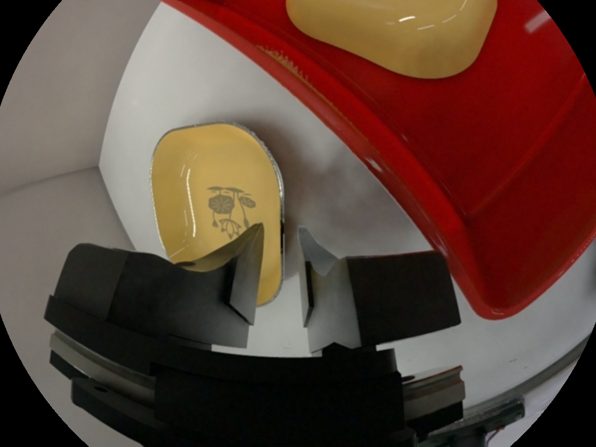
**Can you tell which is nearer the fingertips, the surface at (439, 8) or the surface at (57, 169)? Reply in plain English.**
Between the surface at (57, 169) and the surface at (439, 8), the end-of-arm tool is nearest to the surface at (439, 8).

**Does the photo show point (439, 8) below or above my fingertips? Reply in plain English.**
In the photo, point (439, 8) is above the fingertips.

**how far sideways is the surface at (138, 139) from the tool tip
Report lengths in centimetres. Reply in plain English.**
The side-to-side move that centers the gripper on the surface at (138, 139) is 19.8 centimeters to the left.

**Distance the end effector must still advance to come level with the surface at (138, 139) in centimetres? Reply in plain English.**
Counting only the direction the gripper points, the surface at (138, 139) is ahead of the jaw tips by 13.7 centimeters.

